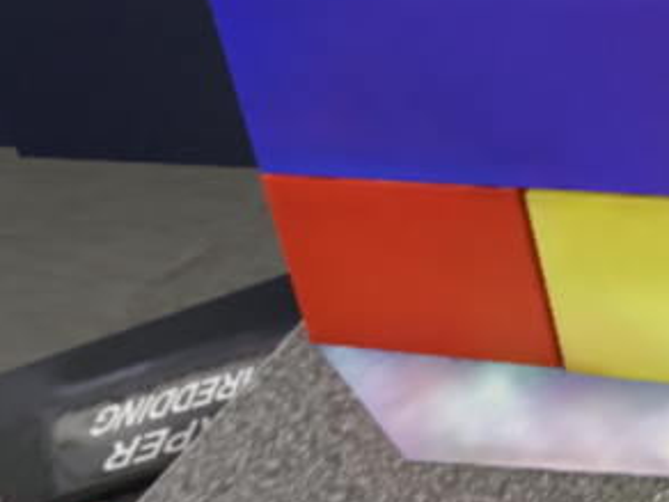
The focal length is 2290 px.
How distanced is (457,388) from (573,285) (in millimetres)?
56

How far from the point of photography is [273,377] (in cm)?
76.0

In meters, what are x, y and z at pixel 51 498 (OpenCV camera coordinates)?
(-0.167, 0.146, 1.367)

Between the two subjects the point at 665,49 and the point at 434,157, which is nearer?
the point at 665,49

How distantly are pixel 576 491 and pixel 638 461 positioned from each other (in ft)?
0.07

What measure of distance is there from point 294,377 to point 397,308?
0.146ft

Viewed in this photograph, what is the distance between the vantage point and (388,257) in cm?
72.9

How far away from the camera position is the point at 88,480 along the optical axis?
4.514ft

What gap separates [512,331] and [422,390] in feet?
0.11

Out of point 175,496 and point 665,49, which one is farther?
point 175,496

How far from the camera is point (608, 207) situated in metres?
0.67

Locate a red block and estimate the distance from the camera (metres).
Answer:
(429,264), 0.721 metres

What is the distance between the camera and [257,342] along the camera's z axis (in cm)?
148.6

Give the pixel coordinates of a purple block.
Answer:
(525, 10)

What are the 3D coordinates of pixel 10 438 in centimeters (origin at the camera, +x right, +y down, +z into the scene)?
(-20.3, 11.8, 145.2)

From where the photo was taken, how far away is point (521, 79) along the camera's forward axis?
66.2cm

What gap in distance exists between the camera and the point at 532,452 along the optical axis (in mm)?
682

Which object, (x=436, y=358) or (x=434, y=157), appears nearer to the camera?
(x=434, y=157)

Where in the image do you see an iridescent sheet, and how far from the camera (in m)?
[457, 399], 0.717 m

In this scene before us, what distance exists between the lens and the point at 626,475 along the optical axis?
2.175 feet
